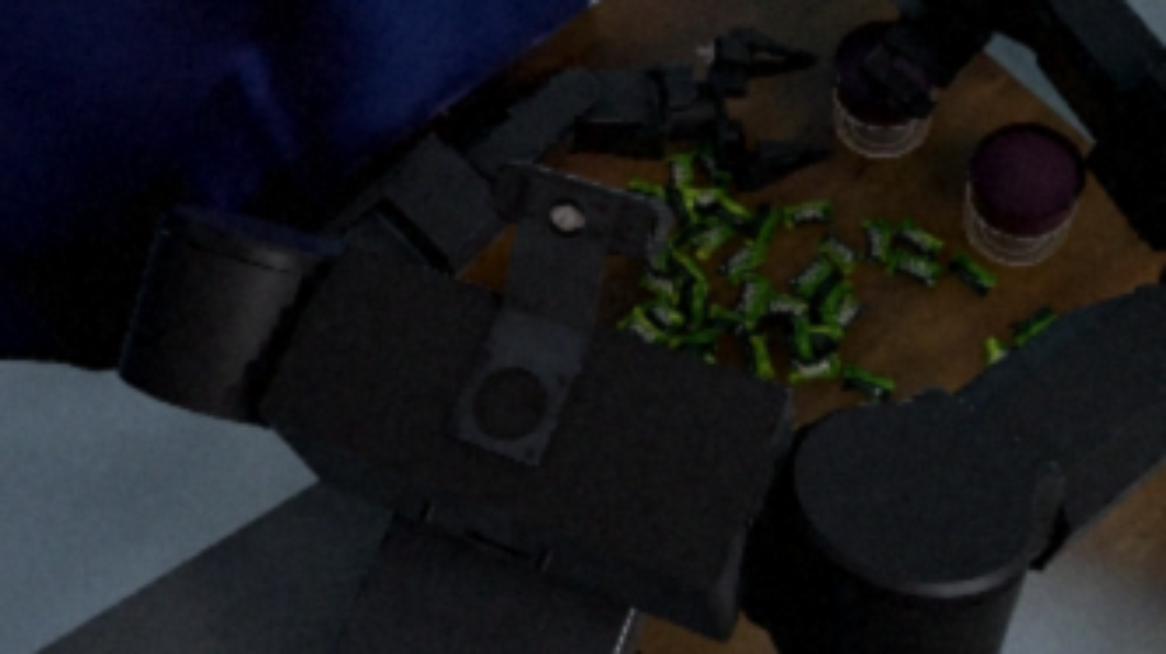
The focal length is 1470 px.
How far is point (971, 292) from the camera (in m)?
1.302
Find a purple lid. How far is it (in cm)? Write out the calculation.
Position in the image: (1010, 162)
Endpoints: (970, 180), (1084, 180)
Size in pixels = 1084 - 970 = 114 px
True size ~ 9.2 cm
Distance from the camera = focal length * true size / size in pixels = 1470 * 9.2 / 114 = 118.6 cm
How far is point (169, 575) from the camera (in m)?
2.110
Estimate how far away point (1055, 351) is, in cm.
79.8
